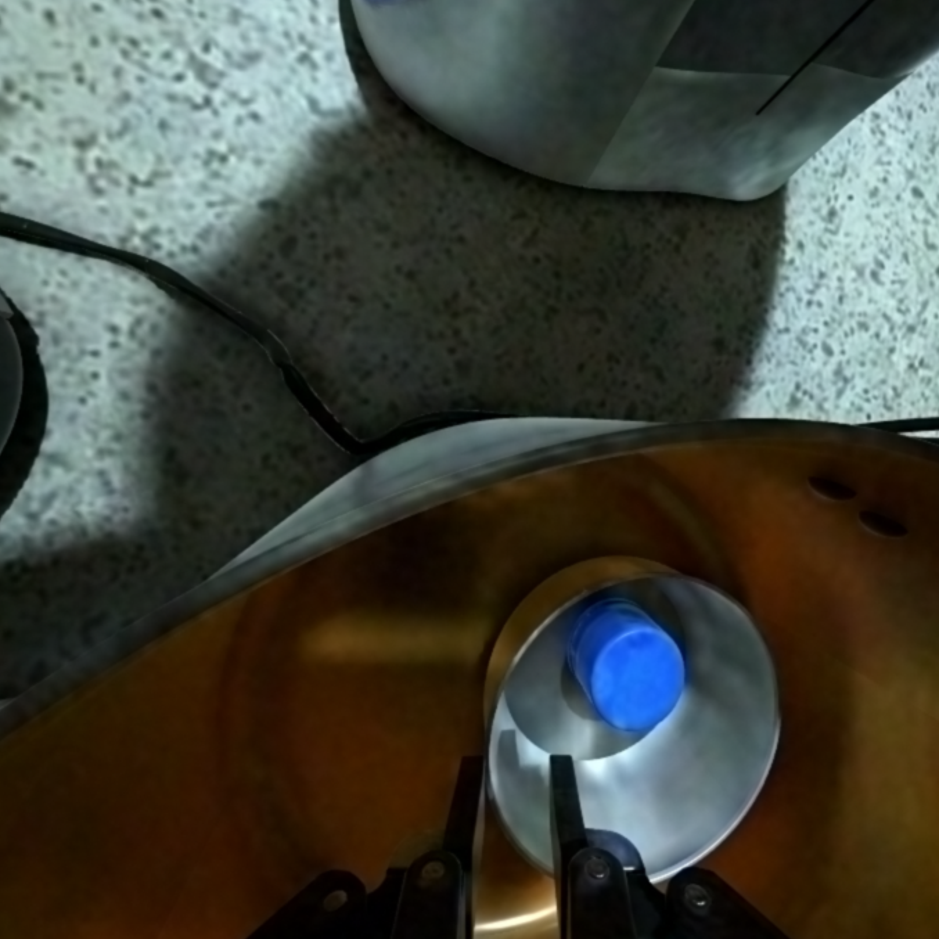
Prompt: Is the point at [272, 715] positioned to the left or right of the gripper in this frame? Reply in plain English.
Response: Should be left.

Prompt: What's the left-right, up-down, front-back correction to get the jaws on the point at [856, 285], in cm? Reply in plain English.
Response: Estimate: 17.1 cm right, 19.2 cm up and 6.1 cm forward.

Prompt: How far across, left or right, is the point at [715, 722] from the jaws, in cm? Reply in plain English.
Response: About 8.5 cm right, I think.

Prompt: How much reach is still needed along the approach axis to get level with the point at [715, 722], in cm? Reply in plain English.
Response: Looks like 5.3 cm.

Prompt: How far to go forward till I'm level with the point at [272, 715], in cm? Reply in plain English.
Response: 3.0 cm ahead.

